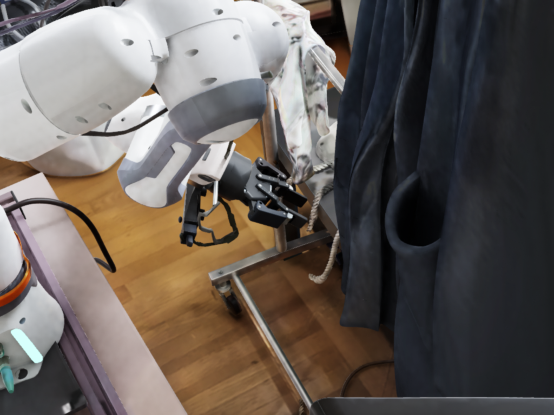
Between the cord at 324,190 and the metal clothes rack at 233,270, the one that lies farther from the camera is the metal clothes rack.
In this photo, of the surface at 75,1 and the surface at 362,104, the more distant one is the surface at 362,104.
Out of the surface at 340,380 and the surface at 359,304, closest to the camera is the surface at 359,304.
The Euclidean distance from the surface at 359,304 to the surface at 340,380 measures 2 ft.
The camera sees the surface at 298,288 at a depth of 7 ft.
The surface at 254,156 is at a depth of 8 ft.
The image puts the surface at 199,91 at a depth of 3 ft.
